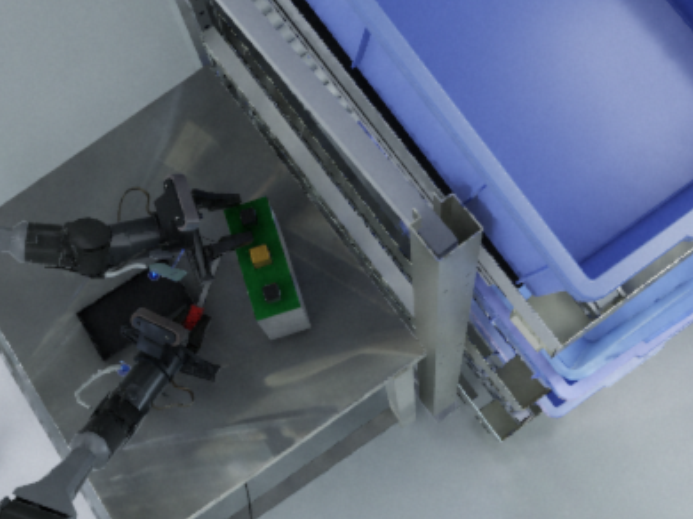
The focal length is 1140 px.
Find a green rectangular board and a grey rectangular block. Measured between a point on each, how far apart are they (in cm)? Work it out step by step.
Green rectangular board: pixel (272, 283), depth ≈ 159.3 cm
Grey rectangular block: pixel (294, 319), depth ≈ 166.1 cm
Offset in the image plane ≈ 6.7 cm
Depth offset = 166.1 − 159.3 = 6.8 cm
Distance = √(offset in the image plane² + depth offset²) = √(6.7² + 6.8²) = 9.5 cm
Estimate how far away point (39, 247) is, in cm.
152.3
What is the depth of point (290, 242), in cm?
179.6
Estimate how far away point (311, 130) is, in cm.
186.4
